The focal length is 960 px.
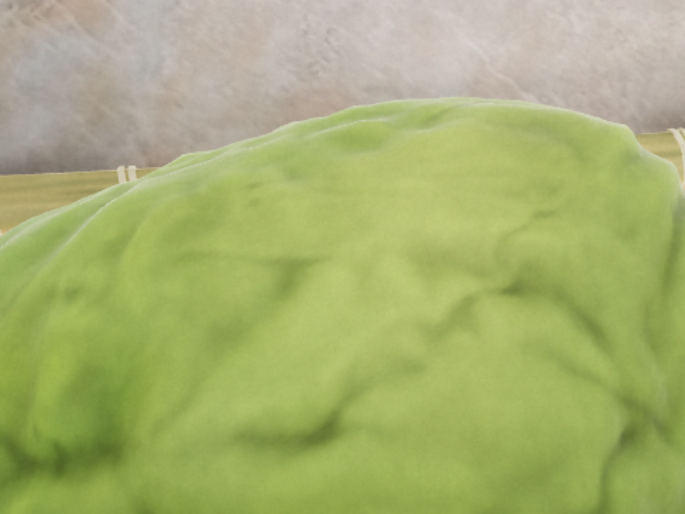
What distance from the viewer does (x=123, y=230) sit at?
0.205ft

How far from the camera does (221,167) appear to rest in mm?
66

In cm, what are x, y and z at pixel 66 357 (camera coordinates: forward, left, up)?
(5.7, 1.6, -0.6)

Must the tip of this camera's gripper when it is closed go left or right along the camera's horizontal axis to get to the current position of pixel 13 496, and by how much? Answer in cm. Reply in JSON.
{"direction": "left", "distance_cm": 2.1}

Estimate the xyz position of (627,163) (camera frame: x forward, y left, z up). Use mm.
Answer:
(66, -20, 6)

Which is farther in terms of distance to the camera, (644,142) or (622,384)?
(644,142)

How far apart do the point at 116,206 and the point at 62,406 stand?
1.5cm

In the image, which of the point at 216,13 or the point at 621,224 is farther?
the point at 216,13

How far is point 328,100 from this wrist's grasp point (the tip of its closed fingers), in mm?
94

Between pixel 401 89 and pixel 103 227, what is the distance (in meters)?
0.122

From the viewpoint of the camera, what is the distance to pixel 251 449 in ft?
0.165

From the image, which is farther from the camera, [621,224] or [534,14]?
[534,14]

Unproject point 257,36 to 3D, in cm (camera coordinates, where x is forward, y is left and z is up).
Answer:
(17.8, 1.6, 4.1)

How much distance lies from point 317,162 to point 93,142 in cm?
12.0

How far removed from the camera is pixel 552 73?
0.180m

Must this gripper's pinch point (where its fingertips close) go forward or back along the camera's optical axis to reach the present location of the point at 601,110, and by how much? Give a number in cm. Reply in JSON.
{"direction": "forward", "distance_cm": 8.1}

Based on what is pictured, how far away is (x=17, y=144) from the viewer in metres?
0.175

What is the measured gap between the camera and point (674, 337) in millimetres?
60

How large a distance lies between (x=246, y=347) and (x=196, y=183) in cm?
1.6

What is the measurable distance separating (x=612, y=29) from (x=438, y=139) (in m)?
0.130

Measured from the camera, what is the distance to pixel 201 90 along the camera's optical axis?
0.177 metres

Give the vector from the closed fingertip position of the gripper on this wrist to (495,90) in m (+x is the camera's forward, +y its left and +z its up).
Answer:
(0.080, -0.027, 0.053)

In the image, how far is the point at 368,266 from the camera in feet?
0.185

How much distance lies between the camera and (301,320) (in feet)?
0.176
